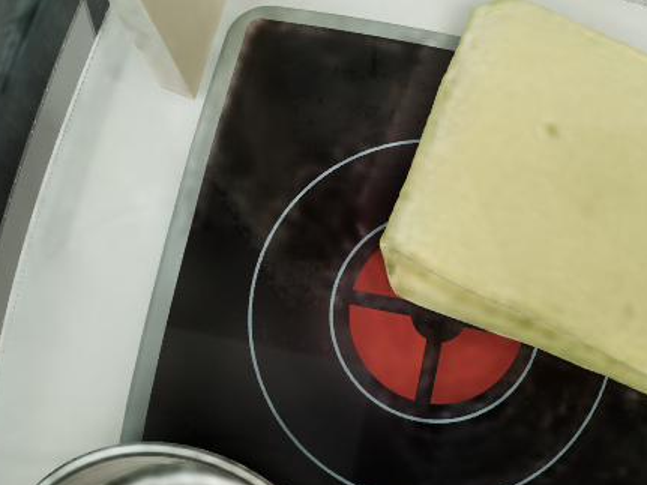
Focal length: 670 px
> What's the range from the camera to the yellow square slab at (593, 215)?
~0.186 metres
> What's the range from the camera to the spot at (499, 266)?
~0.183 metres
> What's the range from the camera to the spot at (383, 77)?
~0.208 metres
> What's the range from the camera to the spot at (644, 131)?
~0.192 metres
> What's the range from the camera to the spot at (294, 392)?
~0.184 metres
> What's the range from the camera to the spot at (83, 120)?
~0.215 metres
